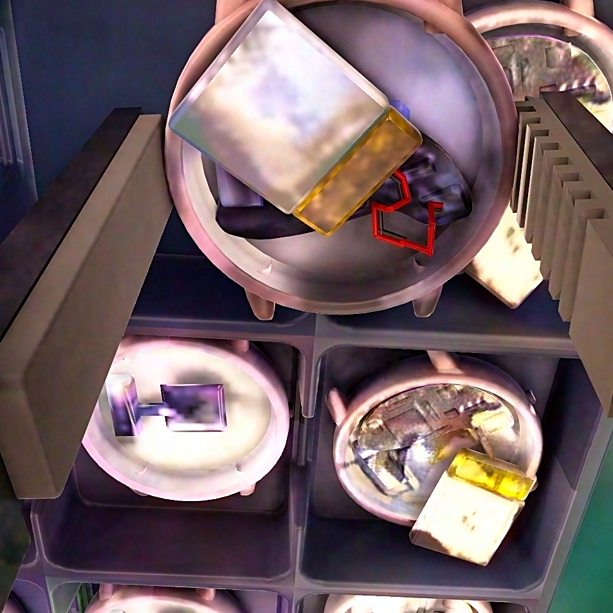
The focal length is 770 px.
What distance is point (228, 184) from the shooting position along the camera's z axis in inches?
3.85

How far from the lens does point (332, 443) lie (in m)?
0.178

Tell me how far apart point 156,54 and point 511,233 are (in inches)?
2.69

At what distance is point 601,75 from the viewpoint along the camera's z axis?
0.125m

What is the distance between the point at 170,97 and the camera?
135mm

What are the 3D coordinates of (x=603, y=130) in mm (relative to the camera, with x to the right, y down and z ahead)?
(32, -19, 83)

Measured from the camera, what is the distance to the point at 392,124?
89mm

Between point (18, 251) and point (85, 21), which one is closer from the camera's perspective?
point (18, 251)

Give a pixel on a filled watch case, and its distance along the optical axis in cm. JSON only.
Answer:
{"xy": [436, 476], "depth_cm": 17.7}

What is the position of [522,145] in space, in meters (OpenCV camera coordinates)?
(0.025, -0.019, 0.090)

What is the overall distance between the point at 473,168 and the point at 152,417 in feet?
0.324

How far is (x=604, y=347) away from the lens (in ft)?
0.206

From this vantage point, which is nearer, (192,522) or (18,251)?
(18,251)

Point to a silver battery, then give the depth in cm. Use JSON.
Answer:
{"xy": [238, 112], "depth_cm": 8.7}

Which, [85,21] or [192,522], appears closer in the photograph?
[85,21]

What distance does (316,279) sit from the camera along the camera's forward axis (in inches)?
4.21

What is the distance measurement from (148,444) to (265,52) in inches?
4.40

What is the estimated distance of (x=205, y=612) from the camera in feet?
0.641

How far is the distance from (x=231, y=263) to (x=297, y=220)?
10 millimetres
